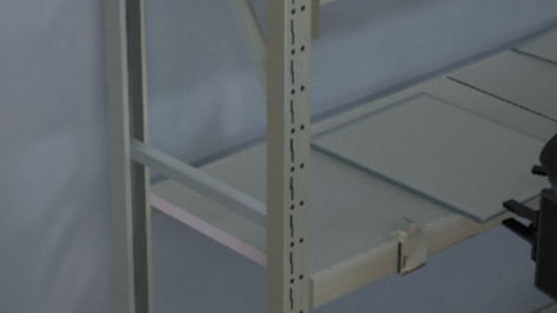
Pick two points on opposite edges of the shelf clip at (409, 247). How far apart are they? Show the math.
Actual size: about 8.3 cm
Edge pixels: (403, 217), (415, 270)
Apparent size = sqrt((415 - 403)^2 + (270 - 217)^2) = 54 px
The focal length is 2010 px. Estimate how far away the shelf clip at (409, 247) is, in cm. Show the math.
Distance = focal length * actual size / apparent size = 2010 * 8.3 / 54 = 308.9 cm
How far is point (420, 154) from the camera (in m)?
3.293
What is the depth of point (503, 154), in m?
3.292
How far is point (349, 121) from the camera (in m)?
3.414
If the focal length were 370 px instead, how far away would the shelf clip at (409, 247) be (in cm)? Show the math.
Distance = focal length * actual size / apparent size = 370 * 8.3 / 54 = 56.9 cm
